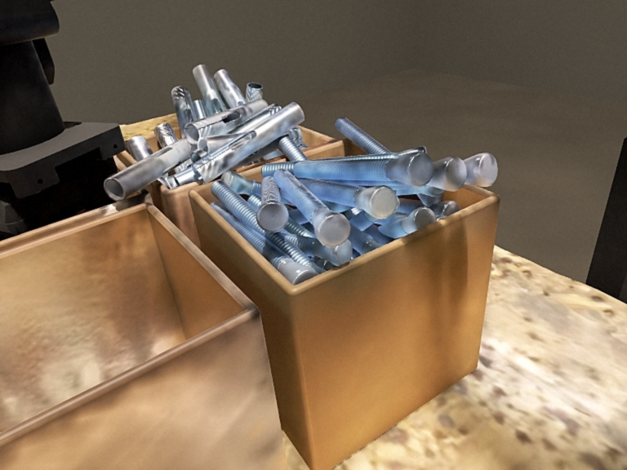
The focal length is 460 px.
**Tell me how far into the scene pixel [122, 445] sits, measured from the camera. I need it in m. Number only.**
0.142

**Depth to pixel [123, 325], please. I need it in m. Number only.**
0.249

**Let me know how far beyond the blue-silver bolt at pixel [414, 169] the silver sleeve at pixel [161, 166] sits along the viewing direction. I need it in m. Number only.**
0.086

